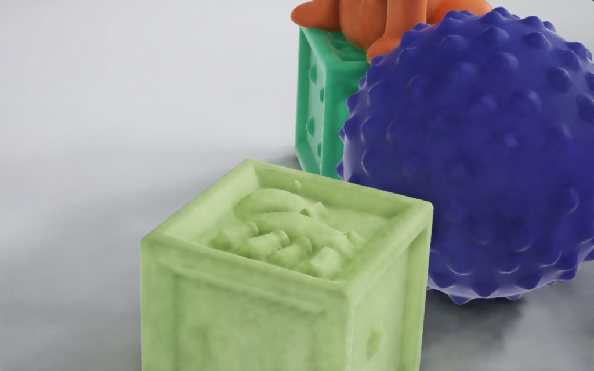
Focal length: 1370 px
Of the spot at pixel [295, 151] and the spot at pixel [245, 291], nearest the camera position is the spot at pixel [245, 291].
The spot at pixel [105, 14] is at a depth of 63.6 centimetres.
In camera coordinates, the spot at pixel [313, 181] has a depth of 35.4 centimetres.
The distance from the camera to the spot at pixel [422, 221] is 33.8 centimetres.
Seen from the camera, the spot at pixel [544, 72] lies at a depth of 36.8 centimetres.
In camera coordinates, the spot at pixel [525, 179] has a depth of 36.0 centimetres.
